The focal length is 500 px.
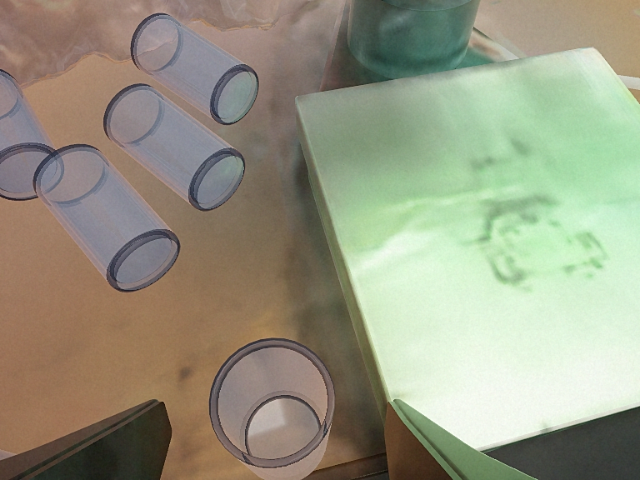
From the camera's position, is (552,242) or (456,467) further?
(552,242)

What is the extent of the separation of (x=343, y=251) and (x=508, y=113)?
8.4 cm

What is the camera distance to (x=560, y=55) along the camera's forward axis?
0.198m

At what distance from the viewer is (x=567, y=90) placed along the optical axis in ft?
0.617

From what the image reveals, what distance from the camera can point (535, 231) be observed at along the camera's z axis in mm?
156

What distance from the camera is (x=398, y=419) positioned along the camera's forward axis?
9.0 centimetres

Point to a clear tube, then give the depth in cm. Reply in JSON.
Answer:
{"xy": [269, 381], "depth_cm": 15.2}

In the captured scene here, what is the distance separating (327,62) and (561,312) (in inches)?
5.66

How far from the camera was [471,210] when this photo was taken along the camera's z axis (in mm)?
160

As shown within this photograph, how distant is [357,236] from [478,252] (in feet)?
0.122

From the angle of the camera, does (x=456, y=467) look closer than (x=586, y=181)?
Yes

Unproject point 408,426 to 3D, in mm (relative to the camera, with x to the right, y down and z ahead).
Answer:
(15, 31, 83)

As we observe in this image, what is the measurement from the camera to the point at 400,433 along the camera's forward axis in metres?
0.088

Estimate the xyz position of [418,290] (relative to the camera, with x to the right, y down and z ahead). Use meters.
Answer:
(0.029, 0.015, 0.146)

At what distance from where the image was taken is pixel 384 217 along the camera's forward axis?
0.519ft

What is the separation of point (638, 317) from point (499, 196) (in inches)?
2.08

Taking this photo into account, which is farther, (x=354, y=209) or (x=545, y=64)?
(x=545, y=64)

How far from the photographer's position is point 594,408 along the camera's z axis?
129 mm
